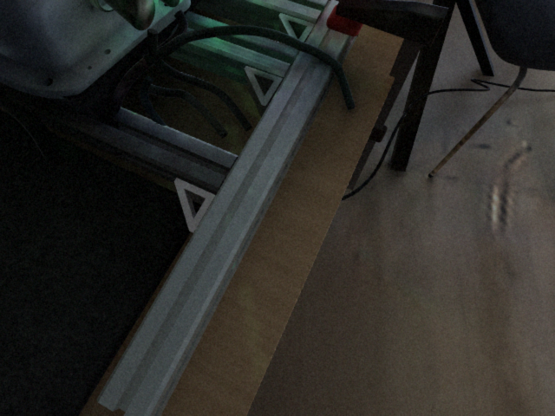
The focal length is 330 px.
Q1. The chair at (532, 29): less than 1 m from camera? Reply YES or NO.
A1. YES

Q2. The spot at (351, 28) closer than 0.2 m to the lens? Reply YES or NO.
A2. NO

Q3. distance camera the spot at (261, 256)
(Unit: meters)
A3. 0.287

Q4. How far back from the lens is the spot at (314, 67) in meters?
A4. 0.323

Q5. Can you measure the spot at (55, 266) to the chair at (532, 29) in meters?
A5. 0.964

Q6. Would you say the spot at (55, 266) sits under 0.5 m away from the camera? Reply YES or NO.
A6. YES

Q7. Tell me the distance from the viewpoint to the spot at (10, 226). (Unit: meters)
A7. 0.288

Q8. distance from camera to the spot at (270, 309) in meters?
A8. 0.272

